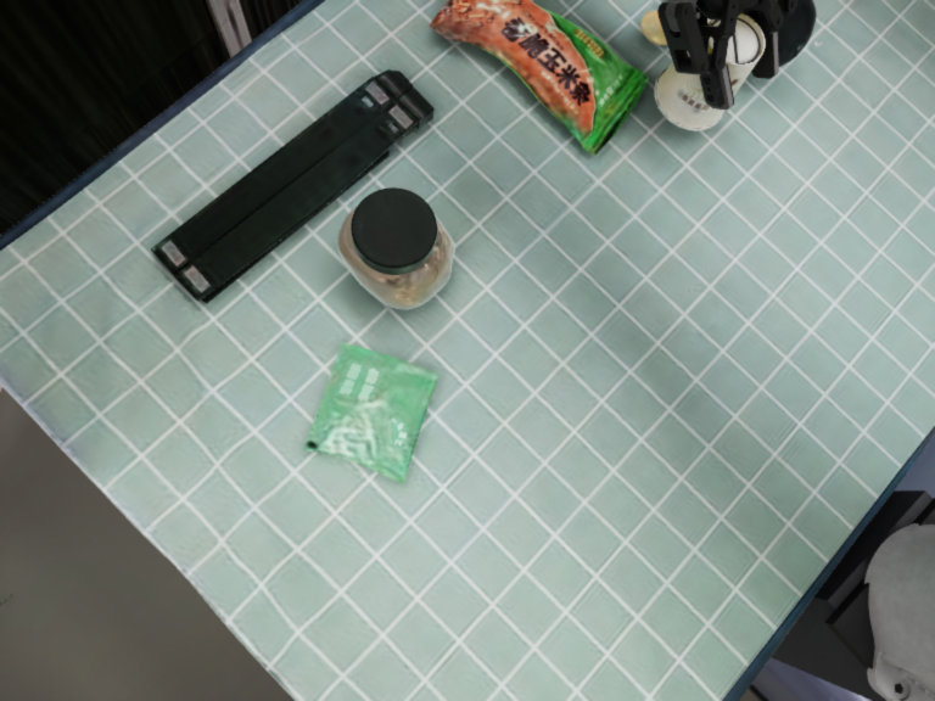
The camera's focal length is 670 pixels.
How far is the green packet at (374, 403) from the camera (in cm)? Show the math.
Physical size ≈ 9.3 cm
Edge pixels: (354, 462), (391, 356)
Size in the image = sqrt((391 - 354)^2 + (462 - 356)^2) = 112 px
Distance from the camera = focal length * physical size / size in the image = 670 * 9.3 / 112 = 55.6 cm
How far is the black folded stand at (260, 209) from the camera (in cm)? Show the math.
Physical size ≈ 26.9 cm
Edge pixels: (176, 278), (413, 86)
Size in the image = sqrt((413 - 176)^2 + (278 - 86)^2) = 305 px
Distance from the camera = focal length * physical size / size in the image = 670 * 26.9 / 305 = 59.1 cm
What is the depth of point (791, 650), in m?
0.738
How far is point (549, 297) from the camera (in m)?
0.602
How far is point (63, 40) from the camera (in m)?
0.906
